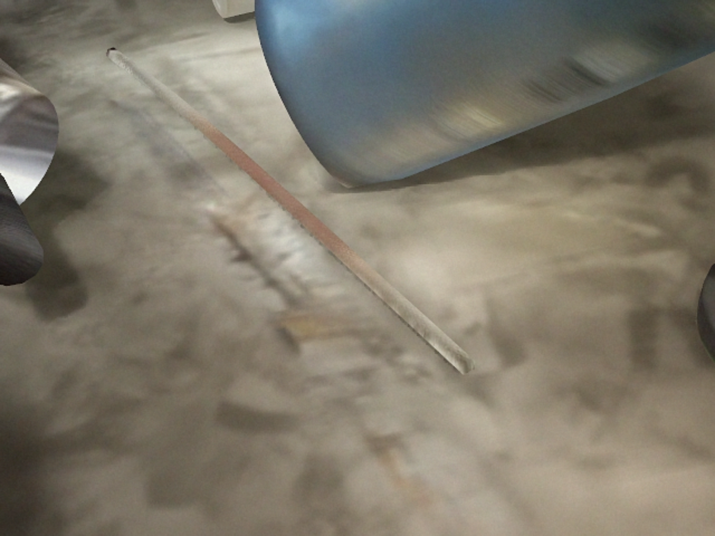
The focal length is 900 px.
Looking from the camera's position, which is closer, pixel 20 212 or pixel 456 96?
pixel 20 212

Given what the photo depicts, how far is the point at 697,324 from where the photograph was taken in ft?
0.79

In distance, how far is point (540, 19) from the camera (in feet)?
0.78

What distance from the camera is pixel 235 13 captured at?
38.4cm

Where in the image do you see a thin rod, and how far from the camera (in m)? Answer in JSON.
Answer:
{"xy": [461, 365], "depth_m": 0.229}

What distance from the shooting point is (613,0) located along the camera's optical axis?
0.23 metres

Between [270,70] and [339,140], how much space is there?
29 mm

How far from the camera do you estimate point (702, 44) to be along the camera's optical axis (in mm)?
249

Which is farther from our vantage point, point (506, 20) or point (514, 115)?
point (514, 115)

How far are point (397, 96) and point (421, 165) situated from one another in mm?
33

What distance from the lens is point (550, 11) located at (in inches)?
9.35

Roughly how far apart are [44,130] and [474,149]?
129 millimetres

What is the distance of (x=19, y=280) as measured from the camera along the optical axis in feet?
0.75

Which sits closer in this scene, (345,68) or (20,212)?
(20,212)

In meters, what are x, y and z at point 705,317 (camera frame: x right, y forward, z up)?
(0.090, 0.233, -0.013)

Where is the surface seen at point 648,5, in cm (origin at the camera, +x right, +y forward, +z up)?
(7.6, 23.4, 6.9)

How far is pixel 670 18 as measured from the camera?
9.35 inches
